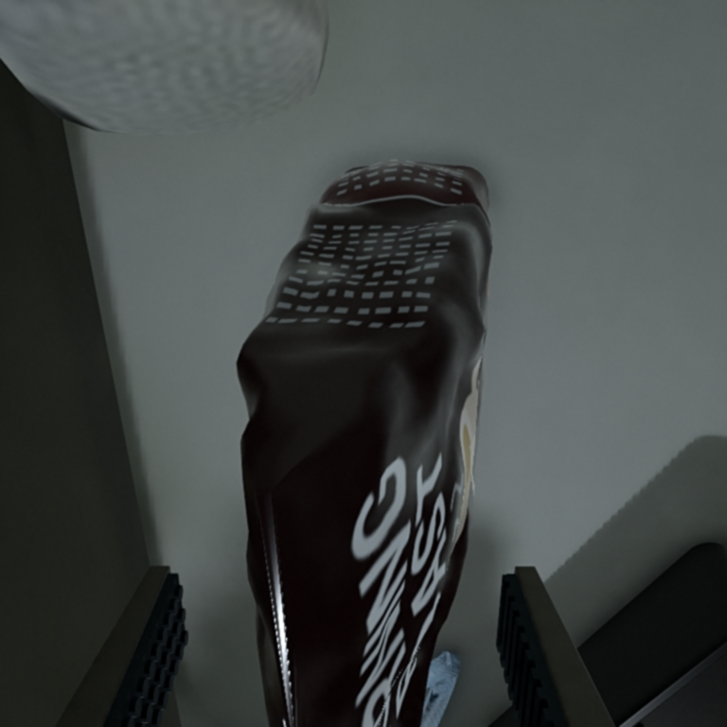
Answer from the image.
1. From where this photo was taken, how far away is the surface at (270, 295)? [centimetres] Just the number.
16.0
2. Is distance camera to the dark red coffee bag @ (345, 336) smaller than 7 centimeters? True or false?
false
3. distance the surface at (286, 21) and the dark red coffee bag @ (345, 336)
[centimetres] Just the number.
7.7
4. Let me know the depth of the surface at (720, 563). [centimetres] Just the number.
32.2
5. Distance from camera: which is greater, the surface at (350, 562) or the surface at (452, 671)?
surface at (452, 671)
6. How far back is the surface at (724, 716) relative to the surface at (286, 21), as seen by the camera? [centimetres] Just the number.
31.8
